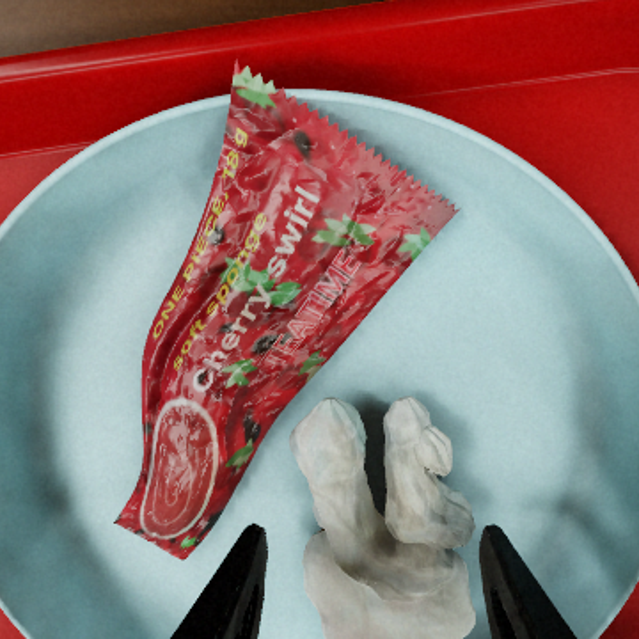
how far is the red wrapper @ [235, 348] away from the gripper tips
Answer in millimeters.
64 mm
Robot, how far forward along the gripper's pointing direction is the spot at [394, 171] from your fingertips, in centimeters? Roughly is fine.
4 cm
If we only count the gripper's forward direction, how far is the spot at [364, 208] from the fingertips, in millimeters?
36 mm
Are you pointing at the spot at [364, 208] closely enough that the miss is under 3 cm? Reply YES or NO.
NO
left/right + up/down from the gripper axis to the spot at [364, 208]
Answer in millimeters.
2 mm left, 80 mm up
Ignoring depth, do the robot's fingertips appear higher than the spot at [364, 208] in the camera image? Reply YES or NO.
NO
